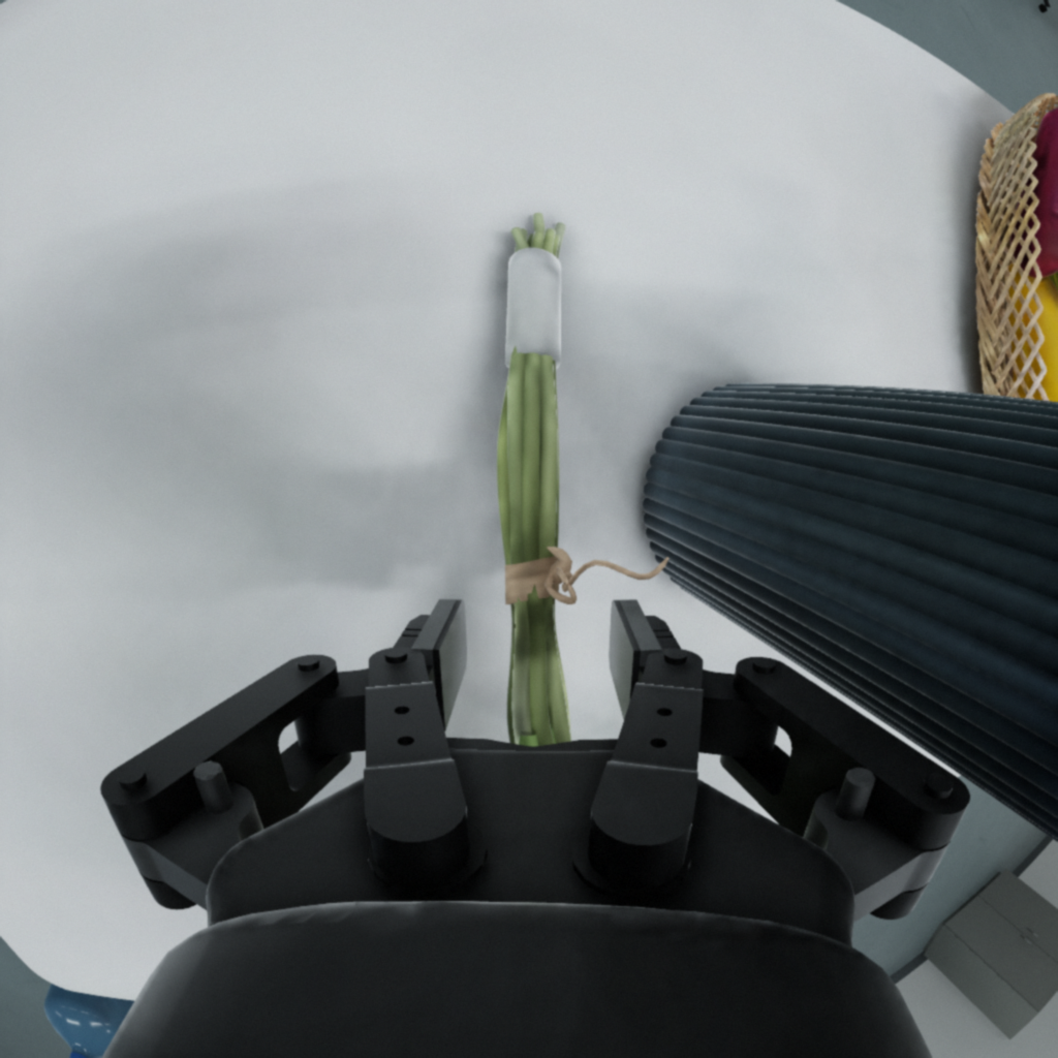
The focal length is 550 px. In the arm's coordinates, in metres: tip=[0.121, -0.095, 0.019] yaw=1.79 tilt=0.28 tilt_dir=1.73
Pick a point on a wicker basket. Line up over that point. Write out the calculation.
Wicker basket: at (991, 277)
Spot straight below the gripper: (533, 631)
Error right in the picture ≈ 0.292 m
Error up in the picture ≈ 0.158 m
Picture right, in the arm's axes = (cos(yaw), sin(yaw)) = (cos(1.79), sin(1.79)) = (-0.217, 0.976)
Picture up, in the arm's axes = (-sin(yaw), cos(yaw)) = (-0.976, -0.217)
Move = error right * picture right + error up * picture up = 0.292 * (-0.217, 0.976) + 0.158 * (-0.976, -0.217) = (-0.218, 0.251) m
Goal = tip + move = (0.121, -0.095) + (-0.218, 0.251) = (-0.097, 0.156) m
Distance to move = sqrt((-0.218)^2 + 0.251^2) = 0.332 m
Lined up to begin with (within 0.02 m)? 0.332 >= 0.02, so no
